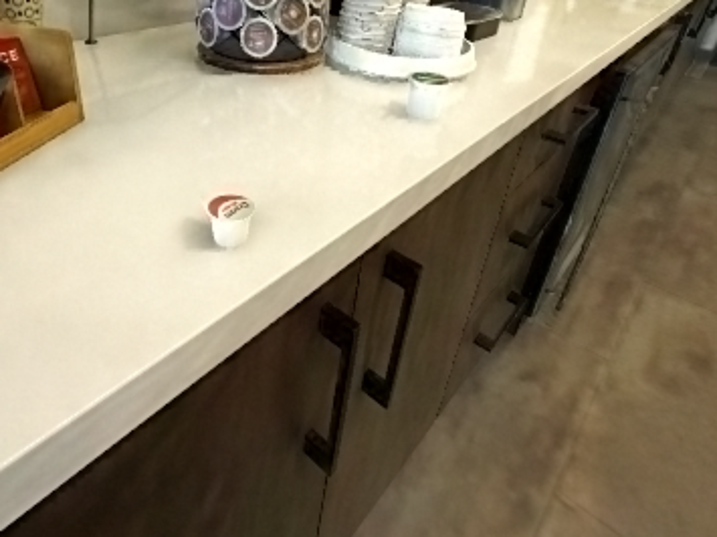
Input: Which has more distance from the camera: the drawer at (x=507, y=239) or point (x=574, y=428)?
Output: Point (x=574, y=428).
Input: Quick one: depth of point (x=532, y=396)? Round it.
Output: 143cm.
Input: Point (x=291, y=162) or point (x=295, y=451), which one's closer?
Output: Point (x=291, y=162).
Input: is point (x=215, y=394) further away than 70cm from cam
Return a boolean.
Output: False
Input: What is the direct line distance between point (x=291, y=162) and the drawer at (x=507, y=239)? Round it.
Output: 66cm.
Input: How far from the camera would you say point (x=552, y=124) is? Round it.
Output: 89cm.
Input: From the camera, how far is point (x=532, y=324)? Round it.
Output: 163cm.
